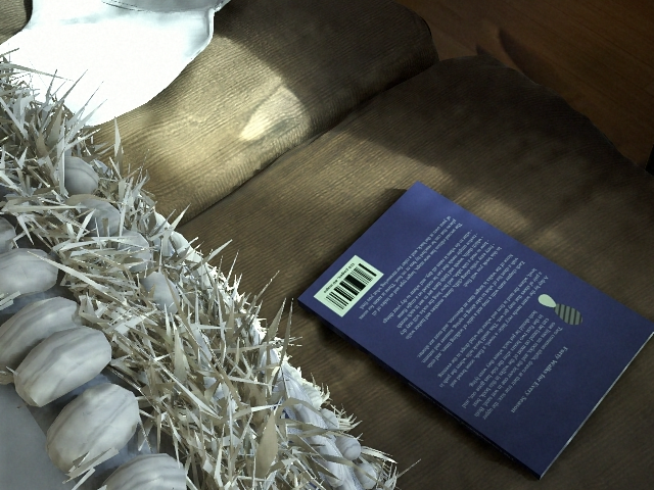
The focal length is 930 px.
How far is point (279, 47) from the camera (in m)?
0.922
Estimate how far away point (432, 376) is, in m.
0.685
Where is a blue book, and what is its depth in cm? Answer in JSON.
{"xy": [522, 344], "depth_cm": 69.4}
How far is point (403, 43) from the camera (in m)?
0.940
